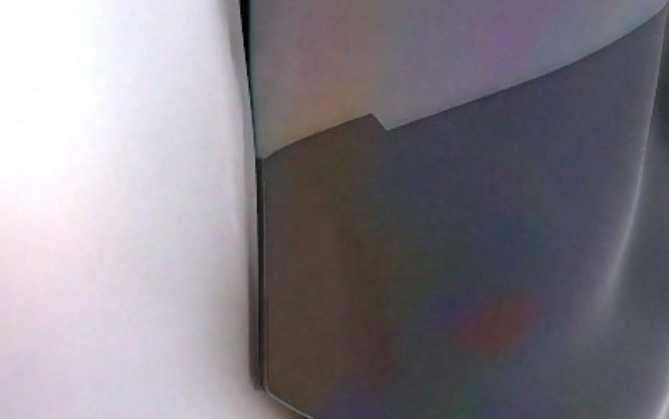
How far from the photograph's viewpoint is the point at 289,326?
17.9 cm

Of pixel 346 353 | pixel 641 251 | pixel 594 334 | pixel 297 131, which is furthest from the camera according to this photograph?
pixel 641 251

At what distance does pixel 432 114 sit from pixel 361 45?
33 mm

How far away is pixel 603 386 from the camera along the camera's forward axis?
25.0 centimetres

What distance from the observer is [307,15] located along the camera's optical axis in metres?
0.16

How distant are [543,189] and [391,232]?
0.184 feet

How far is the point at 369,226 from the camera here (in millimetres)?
194

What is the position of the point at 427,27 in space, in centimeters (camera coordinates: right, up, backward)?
(2.6, 5.2, -17.7)

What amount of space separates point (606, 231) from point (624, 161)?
0.092ft

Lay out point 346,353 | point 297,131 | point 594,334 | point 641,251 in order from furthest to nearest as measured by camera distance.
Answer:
1. point 641,251
2. point 594,334
3. point 346,353
4. point 297,131

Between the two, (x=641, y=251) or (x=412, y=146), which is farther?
(x=641, y=251)

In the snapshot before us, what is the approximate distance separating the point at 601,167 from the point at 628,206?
0.03m

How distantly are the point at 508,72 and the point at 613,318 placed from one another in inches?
4.94

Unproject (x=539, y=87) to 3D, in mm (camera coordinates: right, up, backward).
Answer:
(65, 38, -199)

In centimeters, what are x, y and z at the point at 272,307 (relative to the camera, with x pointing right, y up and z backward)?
(-1.9, -3.0, -17.3)

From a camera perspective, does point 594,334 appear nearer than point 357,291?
No

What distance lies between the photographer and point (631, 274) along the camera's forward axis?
10.60 inches

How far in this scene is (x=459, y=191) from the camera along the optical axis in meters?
0.20

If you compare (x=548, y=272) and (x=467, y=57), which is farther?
(x=548, y=272)

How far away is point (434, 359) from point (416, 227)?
0.176 feet

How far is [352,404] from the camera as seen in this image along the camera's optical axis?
0.669 feet

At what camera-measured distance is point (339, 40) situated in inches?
6.56

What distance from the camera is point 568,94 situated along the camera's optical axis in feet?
0.68
